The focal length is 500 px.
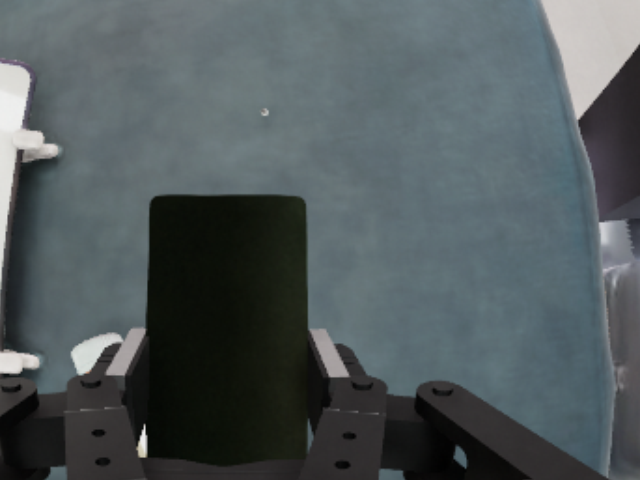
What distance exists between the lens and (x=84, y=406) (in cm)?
9.3

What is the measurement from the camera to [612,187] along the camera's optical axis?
0.546m

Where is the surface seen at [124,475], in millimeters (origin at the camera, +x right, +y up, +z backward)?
(-28, -37, -66)

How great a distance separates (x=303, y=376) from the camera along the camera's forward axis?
144 mm

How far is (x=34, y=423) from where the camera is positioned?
9.2cm

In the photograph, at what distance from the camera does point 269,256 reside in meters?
0.148

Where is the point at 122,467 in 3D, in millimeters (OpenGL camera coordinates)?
(-29, -36, -68)

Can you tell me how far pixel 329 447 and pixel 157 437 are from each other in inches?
2.99

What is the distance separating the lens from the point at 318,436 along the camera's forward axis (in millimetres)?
83

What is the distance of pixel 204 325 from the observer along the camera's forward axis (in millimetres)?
141

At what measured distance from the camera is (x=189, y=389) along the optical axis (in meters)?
0.137

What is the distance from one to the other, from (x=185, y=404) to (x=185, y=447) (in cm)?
1.3

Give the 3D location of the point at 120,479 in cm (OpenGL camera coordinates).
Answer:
(-2.8, -3.7, -6.5)

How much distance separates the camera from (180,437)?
13.4cm
